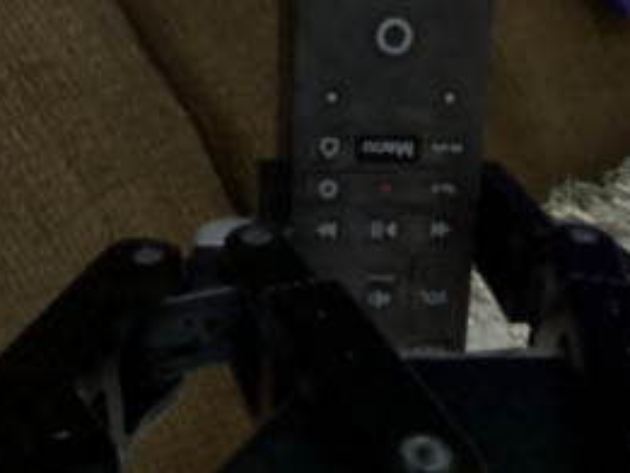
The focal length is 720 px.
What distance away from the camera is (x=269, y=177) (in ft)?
0.50

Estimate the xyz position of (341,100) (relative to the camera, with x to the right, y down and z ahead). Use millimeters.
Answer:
(5, -29, 151)

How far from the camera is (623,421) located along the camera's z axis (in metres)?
0.08

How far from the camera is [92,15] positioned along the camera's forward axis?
0.923ft

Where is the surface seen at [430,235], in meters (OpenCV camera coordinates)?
(0.025, -0.001, 0.163)

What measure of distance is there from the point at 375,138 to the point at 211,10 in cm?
15.5

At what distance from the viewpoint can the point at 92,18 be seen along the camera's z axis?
0.924 feet

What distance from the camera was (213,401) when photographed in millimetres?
333

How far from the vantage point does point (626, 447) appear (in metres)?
0.08

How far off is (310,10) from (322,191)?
3.9 cm

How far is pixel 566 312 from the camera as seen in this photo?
10.7 centimetres

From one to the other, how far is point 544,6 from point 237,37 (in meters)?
0.13

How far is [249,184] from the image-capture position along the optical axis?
317mm

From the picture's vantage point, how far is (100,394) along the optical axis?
0.10 meters

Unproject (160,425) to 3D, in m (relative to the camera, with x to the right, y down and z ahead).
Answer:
(-0.071, 0.084, 0.329)
